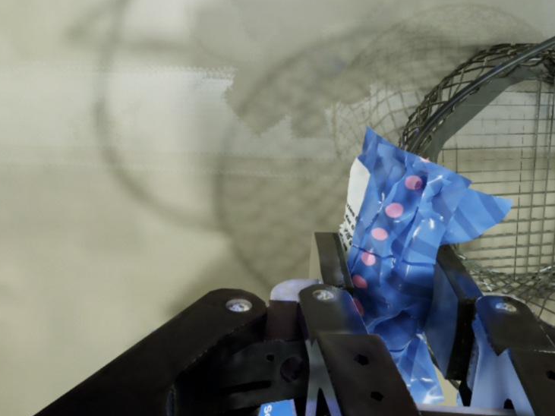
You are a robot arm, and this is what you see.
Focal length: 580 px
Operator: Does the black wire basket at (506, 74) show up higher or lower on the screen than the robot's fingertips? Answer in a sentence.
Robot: The black wire basket at (506, 74) is higher in the picture.
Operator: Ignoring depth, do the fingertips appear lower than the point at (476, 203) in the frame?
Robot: Yes.
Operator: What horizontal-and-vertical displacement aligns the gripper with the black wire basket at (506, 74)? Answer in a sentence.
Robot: Relative to where the gripper currently aims, the black wire basket at (506, 74) lies 5.6 cm right and 4.9 cm up.
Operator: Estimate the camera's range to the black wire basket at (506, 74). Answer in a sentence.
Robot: The black wire basket at (506, 74) lies at roughly 21.7 cm from the camera.
